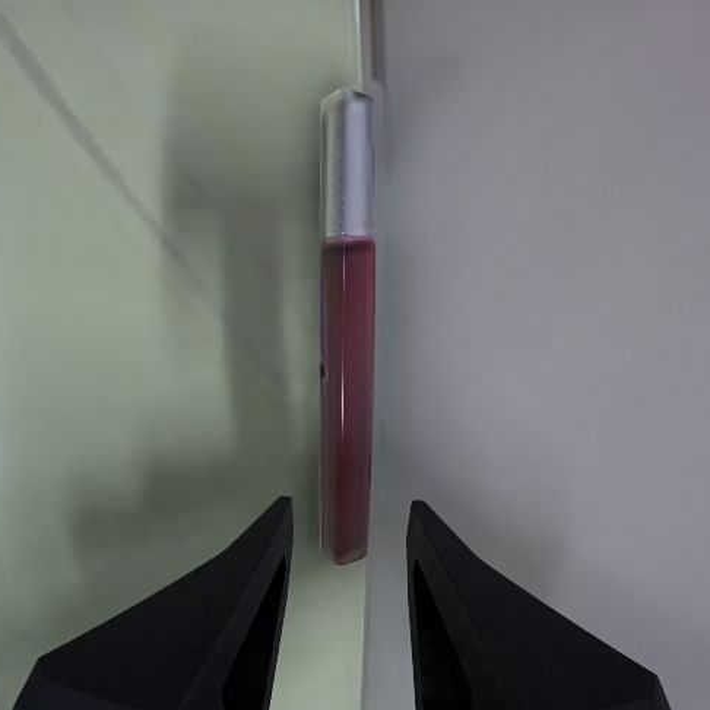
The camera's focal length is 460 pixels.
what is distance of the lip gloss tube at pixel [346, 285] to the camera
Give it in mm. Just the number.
114
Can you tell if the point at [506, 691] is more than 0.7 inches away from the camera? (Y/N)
Y
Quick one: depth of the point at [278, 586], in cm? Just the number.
9.3
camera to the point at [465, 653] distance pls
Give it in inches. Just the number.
2.2
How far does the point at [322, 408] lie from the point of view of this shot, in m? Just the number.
0.125
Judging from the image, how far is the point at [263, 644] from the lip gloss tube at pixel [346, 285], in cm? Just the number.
8.7
